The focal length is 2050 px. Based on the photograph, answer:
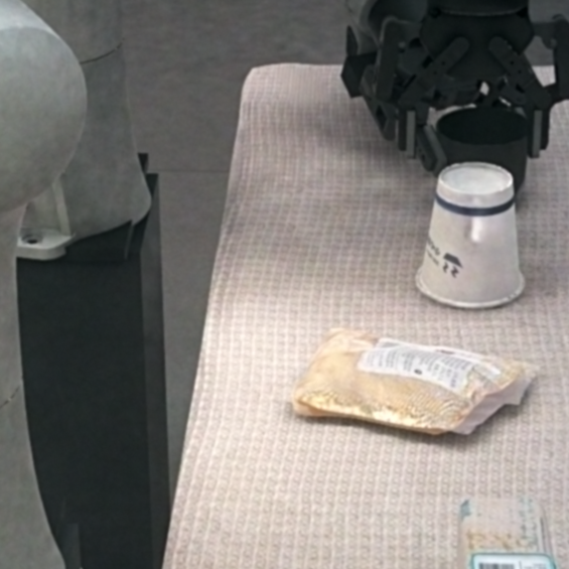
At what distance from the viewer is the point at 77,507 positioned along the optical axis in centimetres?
169.1

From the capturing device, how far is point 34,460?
1.671 m

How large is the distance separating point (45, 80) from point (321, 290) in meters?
0.590

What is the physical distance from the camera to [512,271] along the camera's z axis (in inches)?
58.97

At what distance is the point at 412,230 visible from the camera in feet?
5.257

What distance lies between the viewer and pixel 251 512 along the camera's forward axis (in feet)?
4.145

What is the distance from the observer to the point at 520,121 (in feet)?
5.349

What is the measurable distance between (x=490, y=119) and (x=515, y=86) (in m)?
0.047

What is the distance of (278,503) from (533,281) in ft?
1.129

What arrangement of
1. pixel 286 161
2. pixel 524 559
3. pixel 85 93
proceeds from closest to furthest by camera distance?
pixel 85 93 < pixel 524 559 < pixel 286 161

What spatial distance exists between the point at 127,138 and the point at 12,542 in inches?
20.42

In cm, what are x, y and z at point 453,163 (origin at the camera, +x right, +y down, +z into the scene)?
(13.1, -9.3, 159.7)

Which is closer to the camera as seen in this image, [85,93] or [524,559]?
[85,93]

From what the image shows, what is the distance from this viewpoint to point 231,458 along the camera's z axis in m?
1.315

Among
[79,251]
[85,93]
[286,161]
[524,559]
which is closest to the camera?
[85,93]

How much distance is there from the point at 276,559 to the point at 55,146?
0.359 metres

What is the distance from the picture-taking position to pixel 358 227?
5.270 ft

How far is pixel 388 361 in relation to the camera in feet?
4.456

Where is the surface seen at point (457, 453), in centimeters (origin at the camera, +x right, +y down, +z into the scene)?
(11.2, 10.9, 132.5)

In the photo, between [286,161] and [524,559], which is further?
[286,161]

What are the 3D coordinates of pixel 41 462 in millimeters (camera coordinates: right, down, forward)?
(-199, 146, 1672)

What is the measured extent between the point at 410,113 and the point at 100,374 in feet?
1.075
